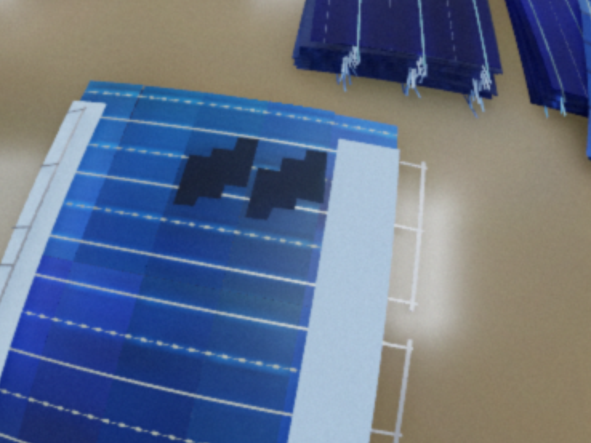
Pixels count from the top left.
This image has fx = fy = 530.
**Question:** what is the distance from camera to point (87, 149) minus the distance to point (77, 429)
Answer in millimetres.
**Answer:** about 68 millimetres

**Question:** Depth ordering question: point (164, 107) in front of the white strip near (341, 387) relative to the camera? Reply YES or NO.
**Answer:** NO

**Question:** What distance is the blue solar cell panel near (202, 379) from the camera at? Answer in millimetres.
**Answer:** about 197 millimetres

